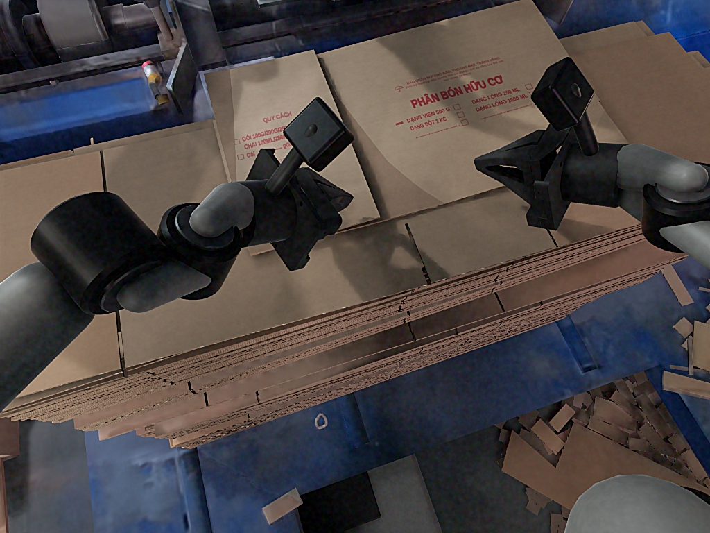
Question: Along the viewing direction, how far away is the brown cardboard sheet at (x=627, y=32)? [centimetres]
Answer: about 66 centimetres

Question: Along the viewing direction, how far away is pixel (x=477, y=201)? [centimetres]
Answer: about 53 centimetres

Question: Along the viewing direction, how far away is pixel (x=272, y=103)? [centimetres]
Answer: about 57 centimetres

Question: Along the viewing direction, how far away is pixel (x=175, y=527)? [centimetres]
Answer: about 96 centimetres

